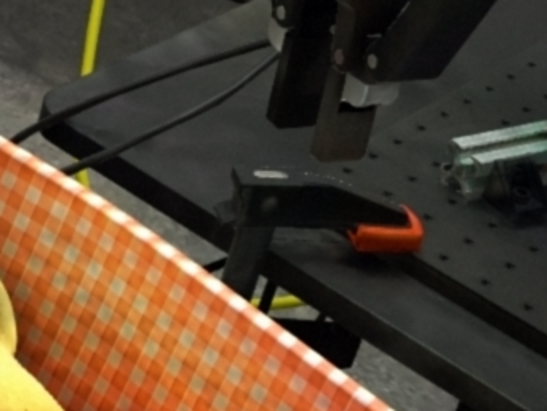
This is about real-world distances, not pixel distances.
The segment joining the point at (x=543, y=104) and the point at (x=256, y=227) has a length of 0.9 feet.
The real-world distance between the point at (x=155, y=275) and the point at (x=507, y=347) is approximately 1.5 feet.
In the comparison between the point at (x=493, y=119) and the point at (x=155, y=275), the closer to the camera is the point at (x=155, y=275).
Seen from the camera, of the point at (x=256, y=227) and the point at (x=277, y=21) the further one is the point at (x=256, y=227).
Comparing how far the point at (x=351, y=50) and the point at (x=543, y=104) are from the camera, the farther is the point at (x=543, y=104).
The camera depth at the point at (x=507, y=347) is 4.1 feet.
